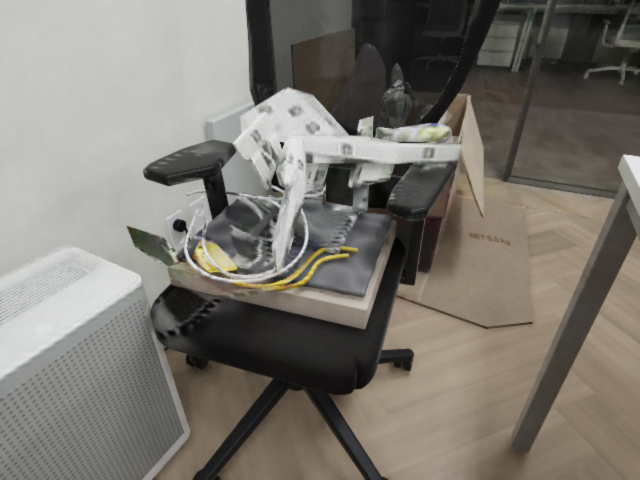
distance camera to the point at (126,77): 1012 millimeters.
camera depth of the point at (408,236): 1498 millimeters.
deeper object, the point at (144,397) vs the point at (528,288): The point at (528,288).
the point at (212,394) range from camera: 1129 millimeters.
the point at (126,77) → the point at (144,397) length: 762 millimeters.
